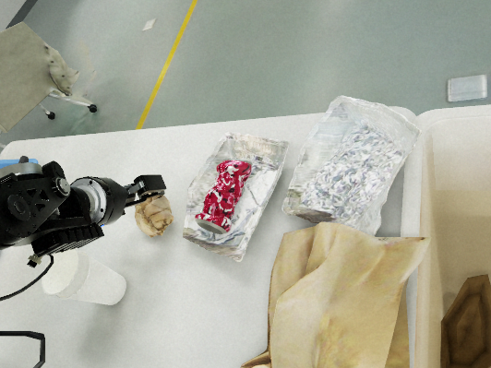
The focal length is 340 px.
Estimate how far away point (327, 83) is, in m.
1.641
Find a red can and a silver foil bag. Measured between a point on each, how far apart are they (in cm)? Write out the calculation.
Red can: pixel (218, 201), depth ≈ 55.9 cm
Silver foil bag: pixel (343, 148), depth ≈ 55.3 cm
Difference across the image ≈ 21.8 cm
Depth difference = 55.9 - 55.3 = 0.6 cm
Distance = sqrt(difference across the image^2 + depth difference^2) = sqrt(21.8^2 + 0.6^2) = 21.8 cm
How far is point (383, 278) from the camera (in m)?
0.370
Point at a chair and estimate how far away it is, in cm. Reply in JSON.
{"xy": [0, 97], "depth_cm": 194.2}
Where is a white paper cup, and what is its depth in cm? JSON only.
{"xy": [104, 289], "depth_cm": 57.5}
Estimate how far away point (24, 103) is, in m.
2.058
